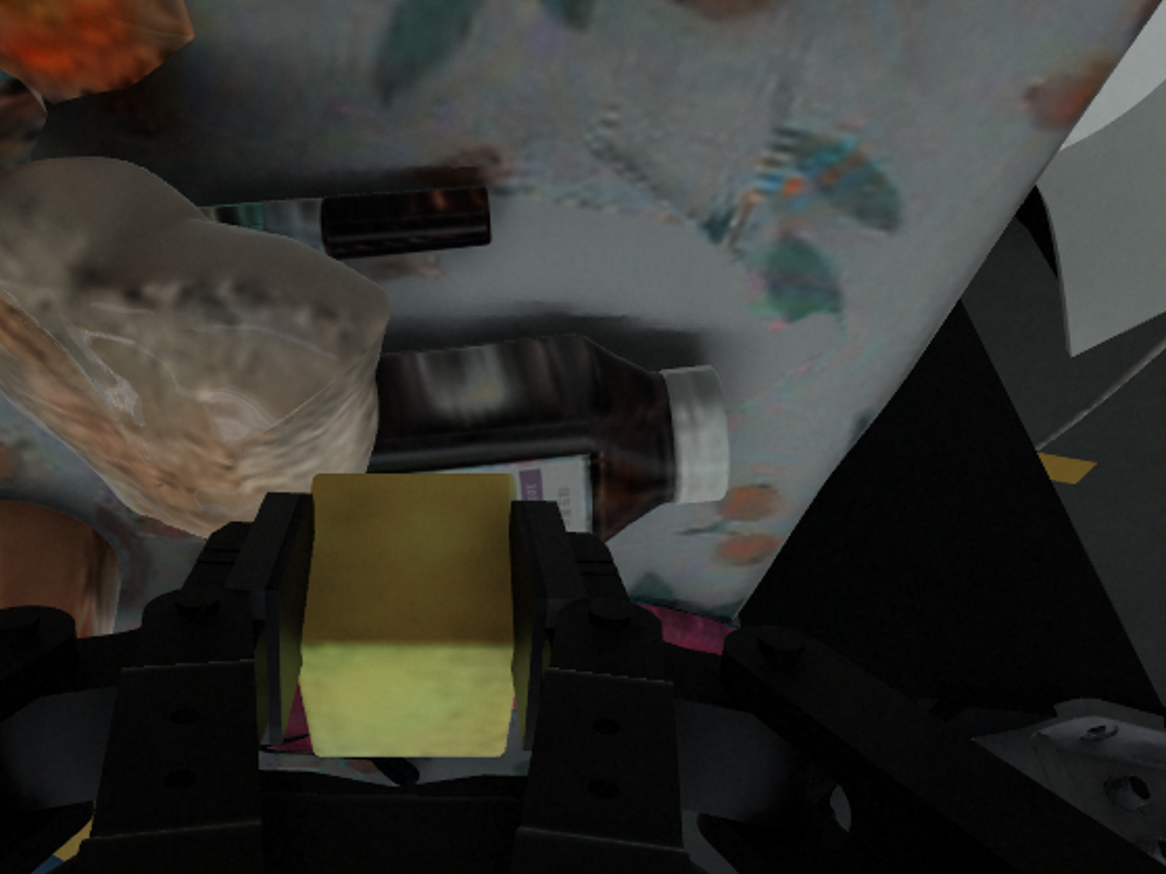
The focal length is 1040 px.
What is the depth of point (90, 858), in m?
0.068
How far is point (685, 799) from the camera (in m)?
0.118
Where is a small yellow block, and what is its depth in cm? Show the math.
Location: (428, 541)
Edges: (405, 757), (409, 473)
Size in pixels = sqrt((409 - 405)**2 + (757 - 473)**2) = 284 px
True size ~ 4.7 cm
Depth = focal length * true size / size in pixels = 1040 * 4.7 / 284 = 17.2 cm
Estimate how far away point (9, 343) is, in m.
0.201
